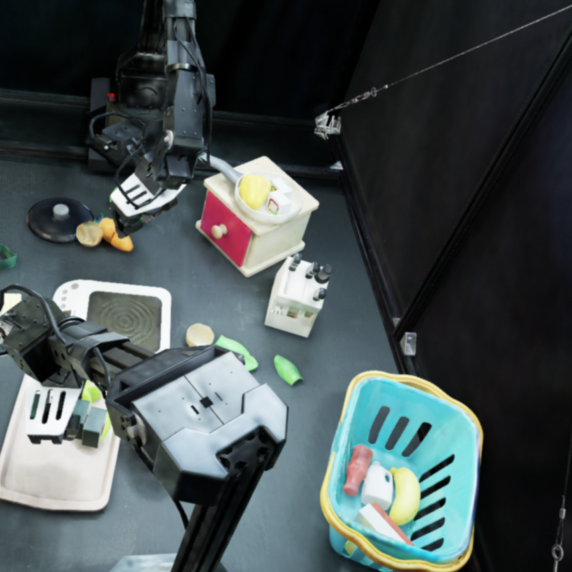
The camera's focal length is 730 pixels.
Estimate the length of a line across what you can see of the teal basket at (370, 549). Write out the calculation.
Physical span ≈ 19.9 cm
Edges: (327, 466), (479, 482)
Span in the image = √((479 − 327)² + (482 − 466)²) = 153 px
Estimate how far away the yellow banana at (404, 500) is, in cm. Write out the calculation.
Physical span ≈ 8.3 cm
Edges: (404, 467), (404, 524)
Span in the image = 524 − 467 = 57 px
Distance from the camera = focal length × physical span / span in the image = 730 × 8.3 / 57 = 106.3 cm
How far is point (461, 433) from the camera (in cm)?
101.2
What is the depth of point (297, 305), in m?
1.14
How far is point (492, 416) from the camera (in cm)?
97.9
